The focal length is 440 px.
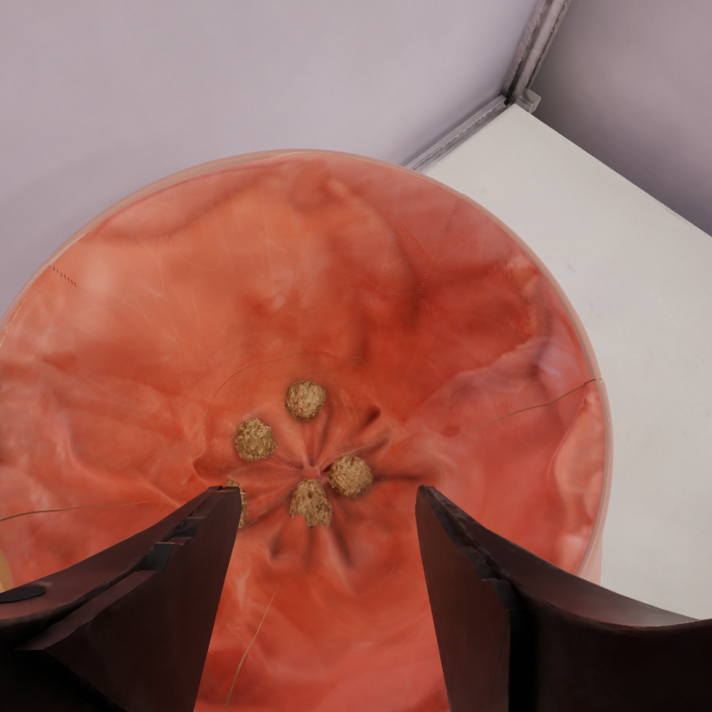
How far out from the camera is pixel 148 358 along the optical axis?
224mm

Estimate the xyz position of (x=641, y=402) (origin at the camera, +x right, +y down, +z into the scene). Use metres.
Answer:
(0.285, 0.048, 0.450)

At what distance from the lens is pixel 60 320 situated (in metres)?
0.177

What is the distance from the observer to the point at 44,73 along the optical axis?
0.224 metres

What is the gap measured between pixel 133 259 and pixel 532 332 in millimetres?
188

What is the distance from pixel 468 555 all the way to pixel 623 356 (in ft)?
1.511

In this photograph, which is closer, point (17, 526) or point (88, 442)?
point (17, 526)

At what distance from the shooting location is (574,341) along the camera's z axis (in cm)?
18.6

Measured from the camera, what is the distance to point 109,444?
21.2cm

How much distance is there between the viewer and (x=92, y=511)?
6.99 inches

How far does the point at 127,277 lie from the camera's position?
20.1 centimetres

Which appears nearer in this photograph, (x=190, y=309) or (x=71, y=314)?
(x=71, y=314)

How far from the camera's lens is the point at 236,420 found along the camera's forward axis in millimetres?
374

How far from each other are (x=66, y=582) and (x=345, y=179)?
20.4 cm

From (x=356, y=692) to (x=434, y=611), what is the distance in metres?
0.061

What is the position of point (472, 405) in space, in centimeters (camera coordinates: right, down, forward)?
(6.6, 2.9, 25.2)

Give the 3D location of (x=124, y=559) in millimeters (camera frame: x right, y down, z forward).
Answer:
(-45, 40, 82)

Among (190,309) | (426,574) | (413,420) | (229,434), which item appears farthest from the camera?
(229,434)

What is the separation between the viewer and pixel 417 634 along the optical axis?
7.23 inches

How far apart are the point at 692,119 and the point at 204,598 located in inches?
27.60

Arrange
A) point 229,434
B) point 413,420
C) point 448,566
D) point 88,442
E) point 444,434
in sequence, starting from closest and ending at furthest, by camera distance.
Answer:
point 448,566 → point 88,442 → point 444,434 → point 413,420 → point 229,434

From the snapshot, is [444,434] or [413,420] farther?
[413,420]

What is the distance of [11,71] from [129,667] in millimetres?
270
